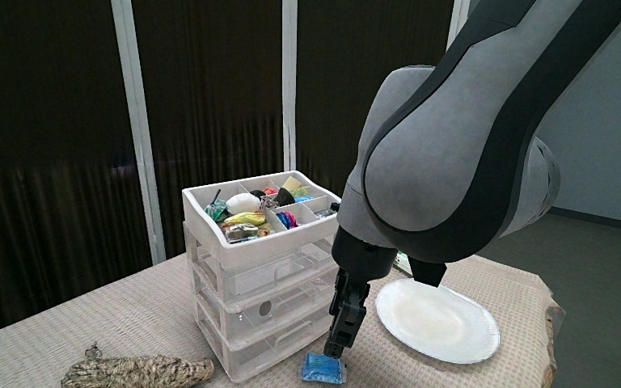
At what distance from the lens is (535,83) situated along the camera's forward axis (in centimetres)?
13.8

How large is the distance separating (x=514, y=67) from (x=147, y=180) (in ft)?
3.641

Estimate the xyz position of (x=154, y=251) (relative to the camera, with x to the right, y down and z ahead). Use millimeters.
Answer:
(-611, 226, 1156)

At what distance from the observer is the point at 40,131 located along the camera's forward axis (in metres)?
0.730

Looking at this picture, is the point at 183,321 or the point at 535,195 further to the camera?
the point at 183,321

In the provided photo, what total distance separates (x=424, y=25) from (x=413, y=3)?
83mm

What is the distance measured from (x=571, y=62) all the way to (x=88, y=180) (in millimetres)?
1069

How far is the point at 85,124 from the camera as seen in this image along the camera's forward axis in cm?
82.2

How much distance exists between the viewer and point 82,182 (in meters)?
0.856

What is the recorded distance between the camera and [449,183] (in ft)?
0.508

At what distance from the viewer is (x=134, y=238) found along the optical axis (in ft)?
3.526

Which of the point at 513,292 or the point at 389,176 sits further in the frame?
the point at 513,292

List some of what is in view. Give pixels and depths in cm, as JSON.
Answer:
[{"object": "white plate", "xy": [450, 315], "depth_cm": 54.8}, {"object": "blue packet", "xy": [320, 370], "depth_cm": 41.8}]

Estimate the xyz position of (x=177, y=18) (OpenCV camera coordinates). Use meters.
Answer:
(-0.396, -0.522, 0.882)

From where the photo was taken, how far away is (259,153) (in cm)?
106.0

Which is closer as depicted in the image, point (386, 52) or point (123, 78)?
point (123, 78)

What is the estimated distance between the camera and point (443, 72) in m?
0.168

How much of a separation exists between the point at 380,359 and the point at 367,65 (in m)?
0.966
